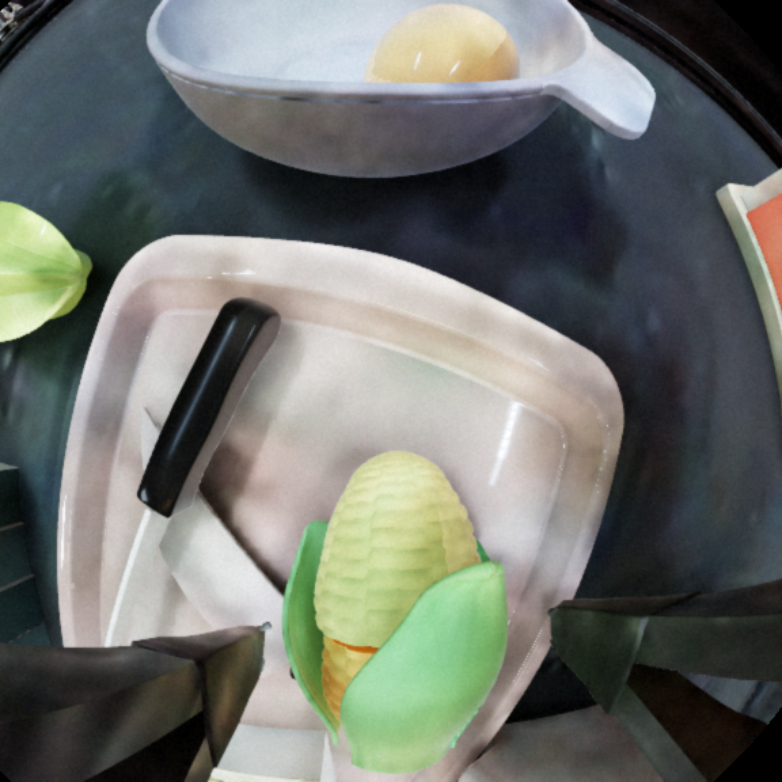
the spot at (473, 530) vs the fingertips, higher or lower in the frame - higher
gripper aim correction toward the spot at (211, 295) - 51 mm left / 79 mm up
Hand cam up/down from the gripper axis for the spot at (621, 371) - up
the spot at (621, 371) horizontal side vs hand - right
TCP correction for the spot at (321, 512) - 22 mm left / 23 mm up
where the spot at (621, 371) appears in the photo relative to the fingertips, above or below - above
